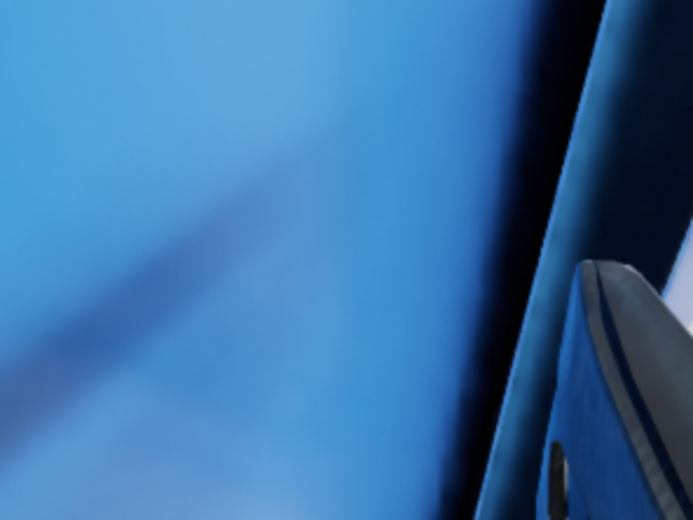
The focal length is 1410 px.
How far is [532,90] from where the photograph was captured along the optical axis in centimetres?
17.8

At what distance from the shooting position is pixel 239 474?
128 mm

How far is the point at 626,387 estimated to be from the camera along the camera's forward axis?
0.266ft

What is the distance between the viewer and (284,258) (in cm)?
11.8

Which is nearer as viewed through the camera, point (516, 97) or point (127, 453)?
point (127, 453)

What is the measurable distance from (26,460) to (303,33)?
1.47 inches

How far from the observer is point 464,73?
0.147m

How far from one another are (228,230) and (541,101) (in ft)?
0.293

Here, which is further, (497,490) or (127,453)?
(497,490)

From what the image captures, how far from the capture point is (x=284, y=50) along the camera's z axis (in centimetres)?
10.2

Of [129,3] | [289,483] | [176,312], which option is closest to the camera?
[129,3]

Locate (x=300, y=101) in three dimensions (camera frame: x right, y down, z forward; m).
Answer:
(-0.004, -0.012, 0.109)

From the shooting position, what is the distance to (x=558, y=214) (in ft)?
0.578

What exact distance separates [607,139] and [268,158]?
8.8 cm

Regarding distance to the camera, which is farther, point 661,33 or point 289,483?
point 661,33

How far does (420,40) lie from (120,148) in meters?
0.051

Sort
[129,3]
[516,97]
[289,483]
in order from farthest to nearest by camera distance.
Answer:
[516,97] > [289,483] > [129,3]

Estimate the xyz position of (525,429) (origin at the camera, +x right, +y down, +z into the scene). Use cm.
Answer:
(2.9, 2.8, 22.8)

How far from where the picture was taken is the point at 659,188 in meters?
0.252

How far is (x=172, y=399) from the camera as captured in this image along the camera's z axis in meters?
0.107

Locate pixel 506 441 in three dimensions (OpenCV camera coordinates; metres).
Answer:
(0.025, 0.028, 0.216)

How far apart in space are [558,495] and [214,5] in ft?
0.129

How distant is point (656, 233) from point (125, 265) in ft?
0.650
